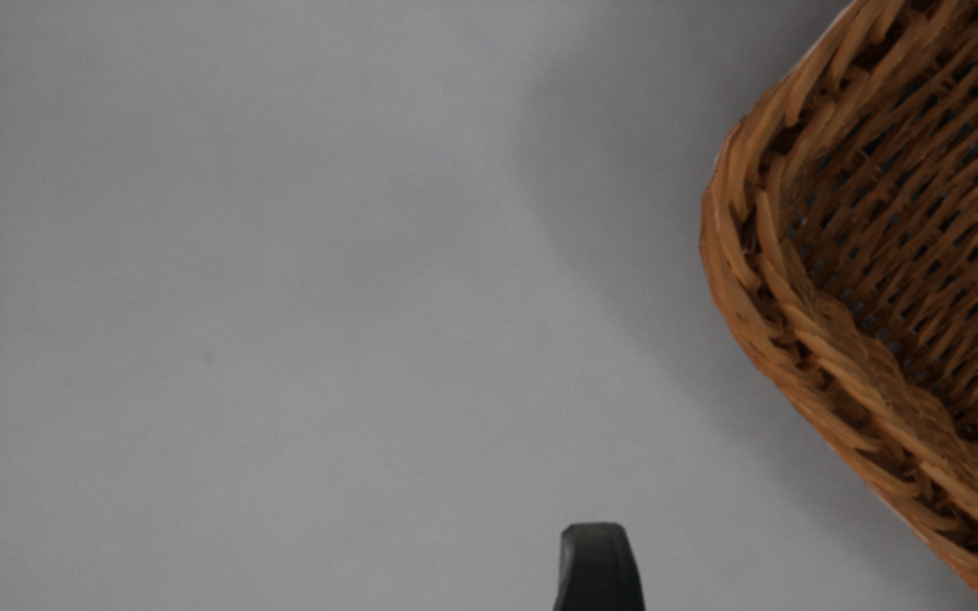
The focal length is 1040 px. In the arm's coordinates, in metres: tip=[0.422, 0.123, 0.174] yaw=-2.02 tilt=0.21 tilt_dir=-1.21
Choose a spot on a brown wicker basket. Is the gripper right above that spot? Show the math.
Brown wicker basket: pixel (832, 391)
Spot straight below the gripper: (596, 301)
Offset right in the image ≈ 0.033 m
Offset up in the image ≈ -0.007 m
Image right, in the arm's axes = (cos(yaw), sin(yaw)) = (cos(-2.02), sin(-2.02)) = (-0.434, -0.901)
Image up, in the arm's axes = (-sin(yaw), cos(yaw)) = (0.901, -0.434)
Move = offset right * image right + offset up * image up = 0.033 * (-0.434, -0.901) + (-0.007) * (0.901, -0.434) = (-0.021, -0.027) m
Goal = tip + move = (0.422, 0.123) + (-0.021, -0.027) = (0.401, 0.096) m
Distance to move = sqrt((-0.021)^2 + (-0.027)^2) = 0.034 m
Lined up (within 0.02 m)? 0.034 >= 0.02, so no
